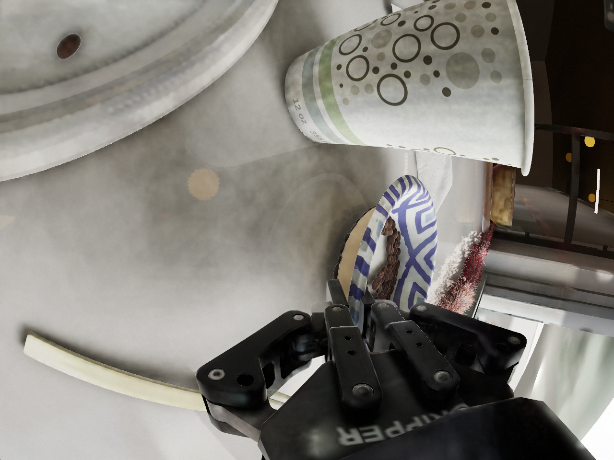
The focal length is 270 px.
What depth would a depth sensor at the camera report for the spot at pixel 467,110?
around 7.3 centimeters

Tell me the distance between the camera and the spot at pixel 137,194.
around 8.6 centimeters

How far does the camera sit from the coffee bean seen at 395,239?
around 23.4 centimeters

